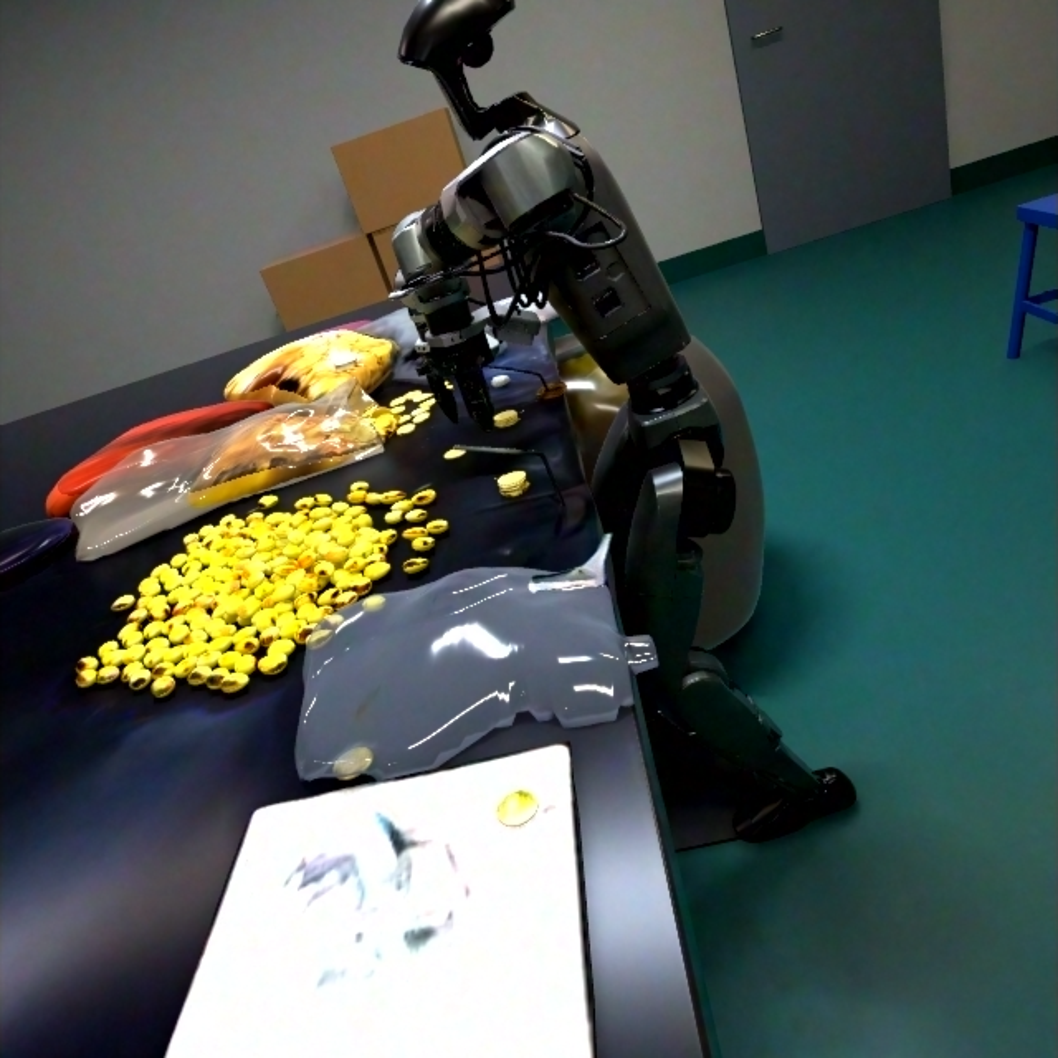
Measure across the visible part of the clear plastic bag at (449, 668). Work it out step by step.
Actual size ≈ 25.7 cm
Endpoints: (301, 708), (616, 624)
Size in pixels = √((616 - 301)² + (708 - 624)²) = 326 px
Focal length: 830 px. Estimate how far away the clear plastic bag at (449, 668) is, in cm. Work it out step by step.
Distance from the camera = focal length · actual size / size in pixels = 830 · 25.7 / 326 = 65.4 cm
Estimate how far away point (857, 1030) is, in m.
1.058
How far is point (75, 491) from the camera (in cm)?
139.5
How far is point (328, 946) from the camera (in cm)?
47.8
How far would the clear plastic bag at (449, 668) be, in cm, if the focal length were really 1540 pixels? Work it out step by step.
Distance from the camera = focal length · actual size / size in pixels = 1540 · 25.7 / 326 = 121.4 cm
